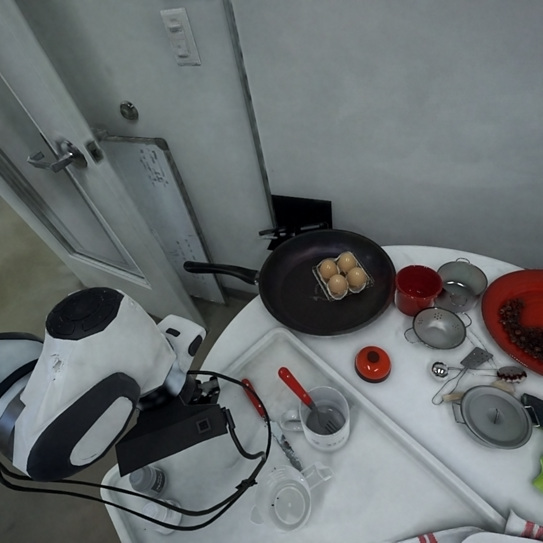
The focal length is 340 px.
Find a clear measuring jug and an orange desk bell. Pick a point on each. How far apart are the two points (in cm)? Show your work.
Clear measuring jug: at (285, 497), depth ≈ 55.2 cm
Orange desk bell: at (378, 368), depth ≈ 63.5 cm
Gap across the image ≈ 25.9 cm
Depth gap = 63.5 − 55.2 = 8.3 cm
Distance = √(gap across the image² + depth gap²) = √(25.9² + 8.3²) = 27.2 cm
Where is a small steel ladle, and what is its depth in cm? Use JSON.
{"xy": [436, 368], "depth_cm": 63.2}
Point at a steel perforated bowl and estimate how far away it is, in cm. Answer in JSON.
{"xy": [438, 339], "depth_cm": 68.4}
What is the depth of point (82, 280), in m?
1.961
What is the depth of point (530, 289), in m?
0.721
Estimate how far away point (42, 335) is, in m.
1.834
